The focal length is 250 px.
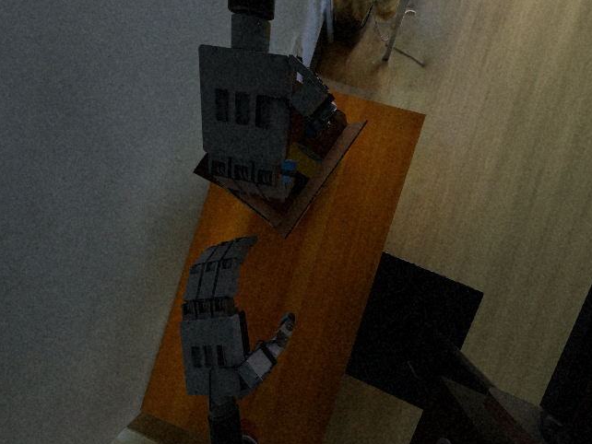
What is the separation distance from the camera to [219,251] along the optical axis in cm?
46.7

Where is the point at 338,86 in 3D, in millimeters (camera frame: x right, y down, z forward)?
(234, -732, 1325)

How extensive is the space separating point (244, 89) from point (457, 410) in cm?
42.7

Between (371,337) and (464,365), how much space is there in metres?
0.385

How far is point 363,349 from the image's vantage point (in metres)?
1.007

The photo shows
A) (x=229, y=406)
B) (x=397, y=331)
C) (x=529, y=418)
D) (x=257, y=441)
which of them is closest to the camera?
(x=529, y=418)

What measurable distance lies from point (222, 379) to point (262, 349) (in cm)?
6.8

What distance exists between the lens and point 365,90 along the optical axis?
1304mm

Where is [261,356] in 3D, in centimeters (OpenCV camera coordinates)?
(-5.1, 20.3, 38.4)

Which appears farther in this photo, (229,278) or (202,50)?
(229,278)

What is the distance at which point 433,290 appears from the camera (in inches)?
38.10

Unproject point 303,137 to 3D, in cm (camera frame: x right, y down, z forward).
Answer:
(2.2, -22.3, 65.7)

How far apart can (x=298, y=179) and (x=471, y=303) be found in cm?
85.4

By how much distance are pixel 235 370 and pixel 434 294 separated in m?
0.871

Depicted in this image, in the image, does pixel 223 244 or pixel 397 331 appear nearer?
pixel 223 244

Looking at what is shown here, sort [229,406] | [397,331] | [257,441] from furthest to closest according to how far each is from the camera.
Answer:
[397,331], [257,441], [229,406]

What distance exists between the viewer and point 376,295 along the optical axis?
1000 millimetres

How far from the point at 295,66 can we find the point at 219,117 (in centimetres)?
10.8

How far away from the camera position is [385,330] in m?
0.994

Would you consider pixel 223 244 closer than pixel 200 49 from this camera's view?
No

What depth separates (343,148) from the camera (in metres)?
0.390

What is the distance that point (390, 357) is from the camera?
99.1cm

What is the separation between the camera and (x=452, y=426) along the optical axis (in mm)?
275
